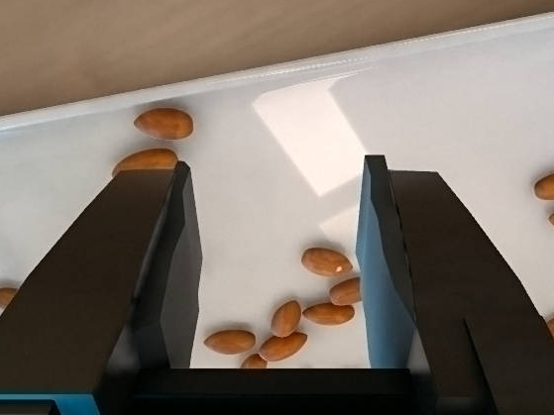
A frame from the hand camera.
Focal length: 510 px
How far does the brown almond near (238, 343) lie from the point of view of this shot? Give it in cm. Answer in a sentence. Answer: Seen from the camera, the brown almond near (238, 343) lies at a depth of 21.4 centimetres.
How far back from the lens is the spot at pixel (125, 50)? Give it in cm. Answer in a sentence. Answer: The spot at pixel (125, 50) lies at roughly 14.4 centimetres from the camera.
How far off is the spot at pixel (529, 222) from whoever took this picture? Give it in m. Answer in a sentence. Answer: The spot at pixel (529, 222) is at a depth of 0.196 metres.
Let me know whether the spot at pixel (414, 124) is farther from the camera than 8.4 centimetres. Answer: yes
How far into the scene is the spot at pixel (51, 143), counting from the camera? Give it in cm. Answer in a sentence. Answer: Relative to the camera, the spot at pixel (51, 143) sits at a depth of 15.8 centimetres.
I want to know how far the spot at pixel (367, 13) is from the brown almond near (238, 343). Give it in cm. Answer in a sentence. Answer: The real-world distance between the spot at pixel (367, 13) and the brown almond near (238, 343) is approximately 13.9 centimetres.
